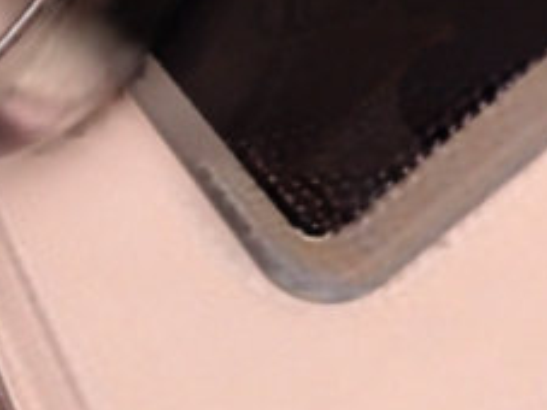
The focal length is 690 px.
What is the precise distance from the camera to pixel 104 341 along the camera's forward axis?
10.8cm

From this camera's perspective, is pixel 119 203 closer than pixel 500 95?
No

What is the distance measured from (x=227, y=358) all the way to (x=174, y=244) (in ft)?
0.065

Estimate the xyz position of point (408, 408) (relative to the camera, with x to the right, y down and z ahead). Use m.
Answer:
(0.016, 0.025, 0.089)

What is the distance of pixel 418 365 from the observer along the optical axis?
9.0cm

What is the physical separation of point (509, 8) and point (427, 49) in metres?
0.011

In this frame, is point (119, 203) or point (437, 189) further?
point (119, 203)

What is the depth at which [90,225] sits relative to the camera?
115mm

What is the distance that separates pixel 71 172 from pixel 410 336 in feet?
0.213

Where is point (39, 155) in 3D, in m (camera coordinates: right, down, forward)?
(-0.044, -0.009, 0.124)

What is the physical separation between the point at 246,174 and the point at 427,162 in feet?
0.085

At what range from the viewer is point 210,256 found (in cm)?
10.5

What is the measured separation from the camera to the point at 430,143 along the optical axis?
9.3 cm

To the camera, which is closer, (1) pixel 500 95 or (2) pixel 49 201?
(1) pixel 500 95

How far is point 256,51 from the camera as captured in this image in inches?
4.23

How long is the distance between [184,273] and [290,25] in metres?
0.042

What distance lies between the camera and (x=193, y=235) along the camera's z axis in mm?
107

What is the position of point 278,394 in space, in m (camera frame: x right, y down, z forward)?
(0.000, 0.026, 0.096)

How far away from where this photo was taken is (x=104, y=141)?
0.119m

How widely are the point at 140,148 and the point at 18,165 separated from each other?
0.028 metres

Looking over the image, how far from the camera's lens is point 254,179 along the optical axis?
0.101 metres
